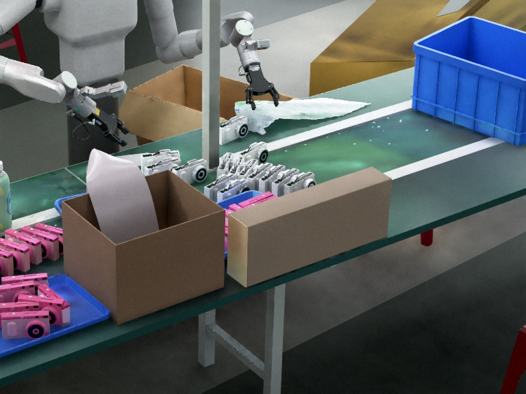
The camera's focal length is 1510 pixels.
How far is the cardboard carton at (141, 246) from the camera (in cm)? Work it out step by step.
Actual span ≈ 45.2 cm
Endpoints: (64, 270), (225, 222)
Span in the image = √((225 - 64)² + (270 - 222)²) = 168 px
Distance from the camera = focal length · actual span / span in the image = 1510 · 45.2 / 168 = 406.3 cm
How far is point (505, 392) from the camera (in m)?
4.507
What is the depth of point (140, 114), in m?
5.190
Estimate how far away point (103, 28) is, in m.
4.697
